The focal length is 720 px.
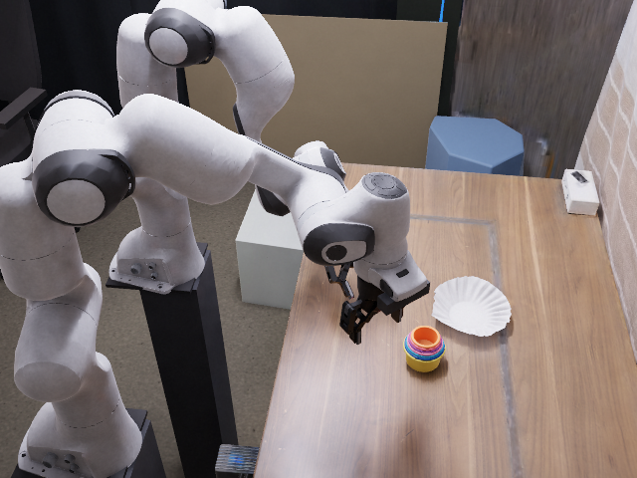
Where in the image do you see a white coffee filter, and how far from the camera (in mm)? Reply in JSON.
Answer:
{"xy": [464, 310], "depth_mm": 1608}

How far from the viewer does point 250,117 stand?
1.335 metres

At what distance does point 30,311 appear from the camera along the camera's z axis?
43.52 inches

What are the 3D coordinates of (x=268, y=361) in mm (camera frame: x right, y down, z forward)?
(-185, 452, 2638)

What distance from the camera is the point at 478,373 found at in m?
1.475

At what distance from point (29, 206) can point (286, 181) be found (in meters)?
0.390

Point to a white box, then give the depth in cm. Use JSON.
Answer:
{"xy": [587, 203], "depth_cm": 183.4}

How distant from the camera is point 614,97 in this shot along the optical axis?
6.104ft

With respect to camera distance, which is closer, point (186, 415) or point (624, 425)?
point (624, 425)

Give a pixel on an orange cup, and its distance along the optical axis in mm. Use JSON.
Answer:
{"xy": [425, 340], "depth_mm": 1495}

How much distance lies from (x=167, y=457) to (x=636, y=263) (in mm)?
1560

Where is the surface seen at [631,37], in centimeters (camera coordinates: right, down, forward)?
(77.0, -49.6, 176.3)

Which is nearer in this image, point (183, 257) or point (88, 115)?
point (88, 115)

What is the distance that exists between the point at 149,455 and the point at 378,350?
511mm

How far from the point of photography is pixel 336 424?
4.546 feet

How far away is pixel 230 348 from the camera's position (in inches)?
105.92

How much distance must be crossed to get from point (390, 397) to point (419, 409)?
0.203 ft

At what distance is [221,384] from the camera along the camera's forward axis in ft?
6.600

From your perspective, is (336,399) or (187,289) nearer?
(336,399)

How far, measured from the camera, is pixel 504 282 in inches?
66.03
